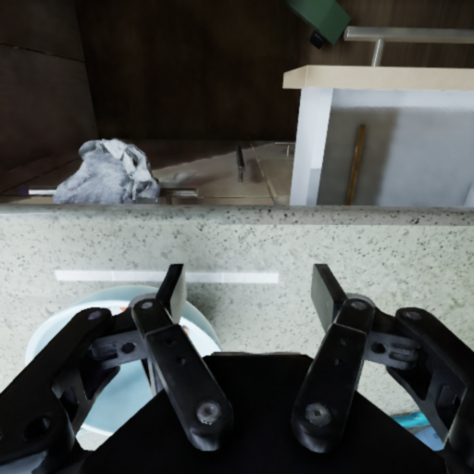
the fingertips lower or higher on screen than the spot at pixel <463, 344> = higher
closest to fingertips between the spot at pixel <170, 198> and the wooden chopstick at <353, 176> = the spot at pixel <170, 198>
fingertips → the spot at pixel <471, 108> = 39.7 cm
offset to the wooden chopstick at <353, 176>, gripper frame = 15.3 cm right / 1.4 cm up / 25.0 cm forward
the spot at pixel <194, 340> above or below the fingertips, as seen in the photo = below
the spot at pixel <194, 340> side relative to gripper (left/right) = left
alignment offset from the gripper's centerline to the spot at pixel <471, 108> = 29.1 cm right / 9.9 cm up
